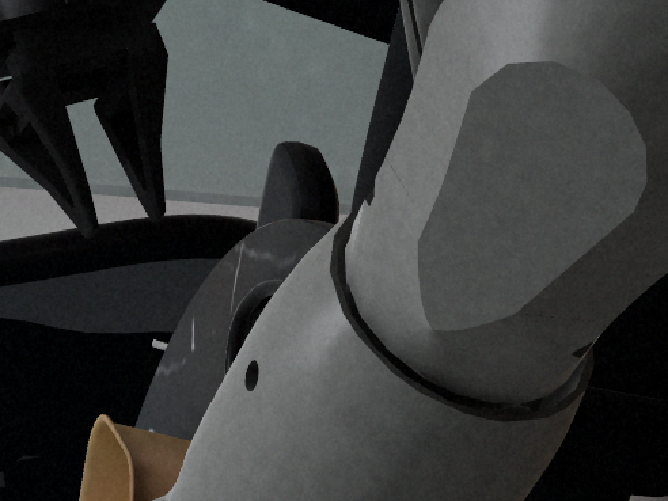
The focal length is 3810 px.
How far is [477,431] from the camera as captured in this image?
47.09 inches

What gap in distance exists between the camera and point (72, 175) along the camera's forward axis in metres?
1.761

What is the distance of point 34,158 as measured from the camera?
5.882 ft

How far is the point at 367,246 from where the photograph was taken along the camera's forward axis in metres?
1.184

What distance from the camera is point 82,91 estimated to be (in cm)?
181.6

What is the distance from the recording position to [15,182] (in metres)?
2.977

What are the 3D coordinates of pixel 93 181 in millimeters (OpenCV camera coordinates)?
(-189, -54, 2994)

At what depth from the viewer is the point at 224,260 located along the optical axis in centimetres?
202.8

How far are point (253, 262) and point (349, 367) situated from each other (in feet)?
2.558

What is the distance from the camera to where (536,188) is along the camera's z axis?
43.90 inches

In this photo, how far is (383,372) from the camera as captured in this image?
119.0cm

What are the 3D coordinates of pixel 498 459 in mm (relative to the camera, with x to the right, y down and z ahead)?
(52, 66, 1208)

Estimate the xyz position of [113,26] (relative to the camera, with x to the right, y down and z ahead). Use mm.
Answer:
(-103, -105, 1783)
